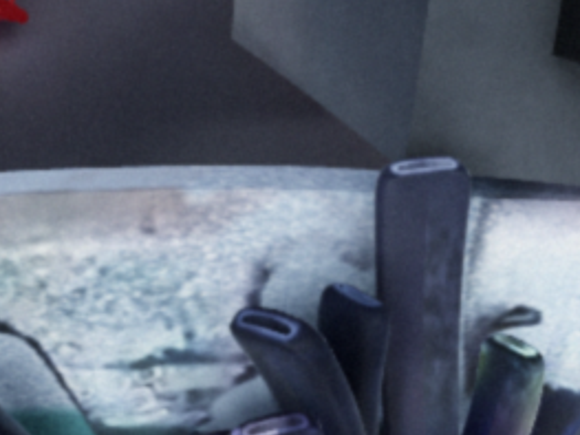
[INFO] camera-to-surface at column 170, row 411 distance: 159 millimeters
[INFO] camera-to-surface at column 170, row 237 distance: 140 millimeters
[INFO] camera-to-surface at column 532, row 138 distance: 149 millimeters
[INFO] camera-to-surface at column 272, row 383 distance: 131 millimeters
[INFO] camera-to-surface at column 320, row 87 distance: 222 millimeters
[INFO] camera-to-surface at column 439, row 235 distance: 139 millimeters
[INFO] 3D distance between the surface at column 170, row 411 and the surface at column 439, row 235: 96 millimeters
